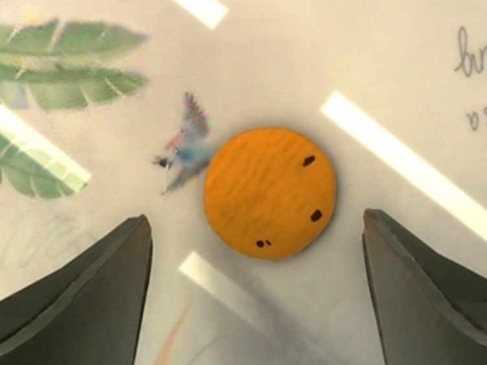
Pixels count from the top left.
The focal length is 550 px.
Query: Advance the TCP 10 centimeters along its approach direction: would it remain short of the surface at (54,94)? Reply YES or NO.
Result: NO
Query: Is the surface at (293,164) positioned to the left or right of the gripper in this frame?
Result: Right
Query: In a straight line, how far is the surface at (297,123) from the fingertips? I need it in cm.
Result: 4.4 centimeters
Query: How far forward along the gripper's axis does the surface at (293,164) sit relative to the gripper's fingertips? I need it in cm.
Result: 2.5 centimeters
